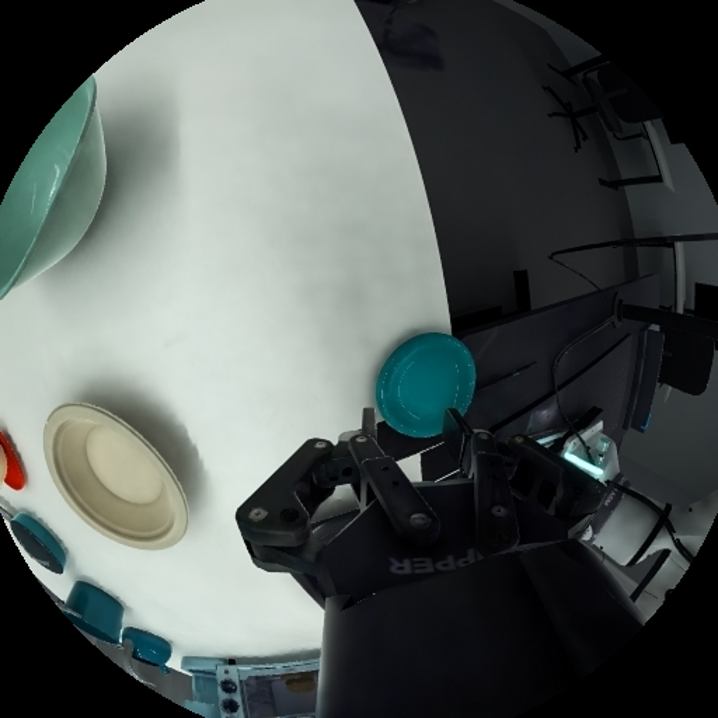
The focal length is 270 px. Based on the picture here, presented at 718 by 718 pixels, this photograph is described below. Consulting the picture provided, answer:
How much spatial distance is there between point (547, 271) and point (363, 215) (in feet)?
5.271

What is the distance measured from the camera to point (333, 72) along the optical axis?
0.141 m

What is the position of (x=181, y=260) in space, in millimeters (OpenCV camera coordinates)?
(-127, -71, 154)

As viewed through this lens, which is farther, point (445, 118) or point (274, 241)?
point (445, 118)

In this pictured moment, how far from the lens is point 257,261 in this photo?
172 millimetres

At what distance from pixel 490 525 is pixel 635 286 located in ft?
2.928

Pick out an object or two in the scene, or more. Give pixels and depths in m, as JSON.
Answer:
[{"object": "beige bowl", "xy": [80, 463], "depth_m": 0.142}, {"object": "small teal plate", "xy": [417, 412], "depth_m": 0.238}]

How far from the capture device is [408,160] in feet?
0.602

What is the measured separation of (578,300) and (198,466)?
58.2 cm

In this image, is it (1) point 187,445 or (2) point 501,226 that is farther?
(2) point 501,226

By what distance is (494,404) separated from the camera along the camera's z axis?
0.332 metres

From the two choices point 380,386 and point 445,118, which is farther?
point 445,118

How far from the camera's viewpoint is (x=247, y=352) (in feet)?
0.607

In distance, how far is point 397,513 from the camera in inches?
2.66

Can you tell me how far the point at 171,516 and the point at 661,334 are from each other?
3.753 ft

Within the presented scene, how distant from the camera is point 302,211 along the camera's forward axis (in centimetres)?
17.2

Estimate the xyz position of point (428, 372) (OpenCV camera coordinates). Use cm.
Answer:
(6.1, 1.2, 23.2)

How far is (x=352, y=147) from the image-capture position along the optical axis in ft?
0.554
